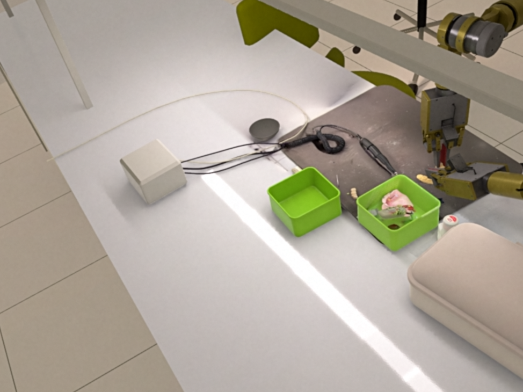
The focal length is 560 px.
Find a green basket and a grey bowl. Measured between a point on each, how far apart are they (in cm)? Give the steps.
Green basket: pixel (308, 193), depth ≈ 141.1 cm
Grey bowl: pixel (262, 129), depth ≈ 164.0 cm
Difference across the image ≈ 21.1 cm
Depth difference = 164.0 - 141.1 = 22.9 cm
Distance = sqrt(difference across the image^2 + depth difference^2) = sqrt(21.1^2 + 22.9^2) = 31.1 cm
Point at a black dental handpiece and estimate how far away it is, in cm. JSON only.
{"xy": [367, 145], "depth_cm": 144.3}
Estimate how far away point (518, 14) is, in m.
1.088
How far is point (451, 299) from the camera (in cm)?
100.6
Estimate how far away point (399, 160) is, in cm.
141.5
